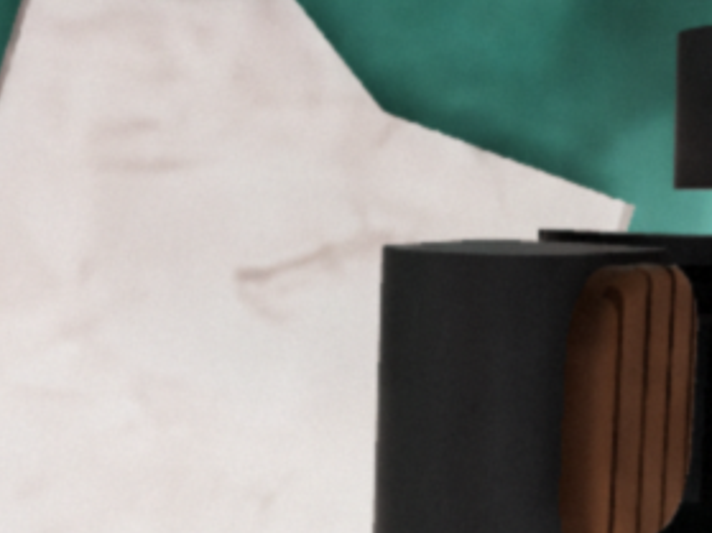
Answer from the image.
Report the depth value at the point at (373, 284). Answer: It's roughly 0.104 meters from the lens.
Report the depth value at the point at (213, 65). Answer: It's roughly 0.088 meters from the lens.
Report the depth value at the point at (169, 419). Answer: It's roughly 0.096 meters from the lens.
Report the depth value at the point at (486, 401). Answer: It's roughly 0.046 meters from the lens.
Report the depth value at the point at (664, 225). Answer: It's roughly 0.134 meters from the lens.
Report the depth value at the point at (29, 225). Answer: It's roughly 0.084 meters from the lens.
